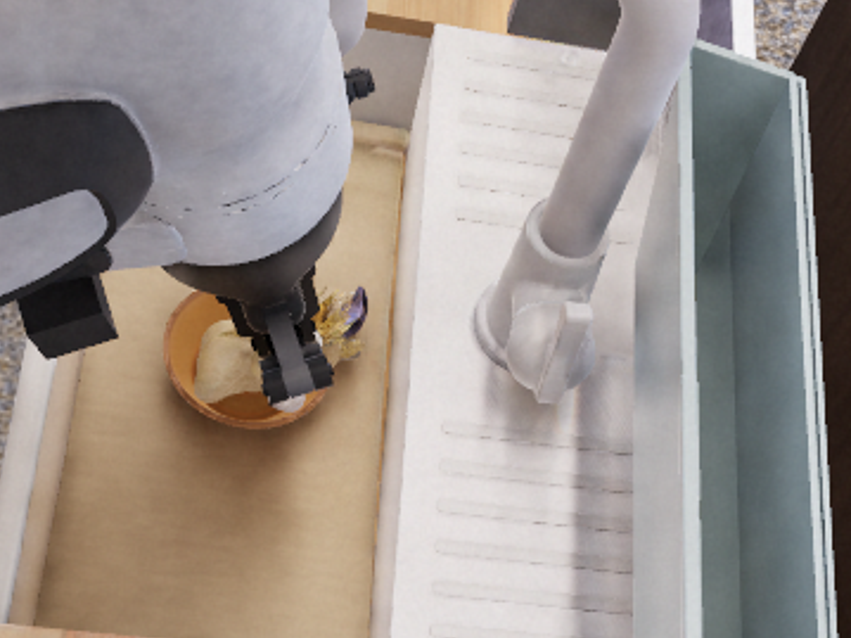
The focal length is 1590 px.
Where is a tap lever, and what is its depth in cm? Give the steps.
Position in the image: (541, 366)
Edges: (549, 304), (549, 403)
Size in pixels = 403 - 304 = 99 px
Real size: about 4.0 cm
Depth = focal length * real size / size in pixels = 1590 * 4.0 / 99 = 64.2 cm
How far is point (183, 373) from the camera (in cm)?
74.7
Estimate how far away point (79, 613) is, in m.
0.70
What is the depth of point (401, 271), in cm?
78.8
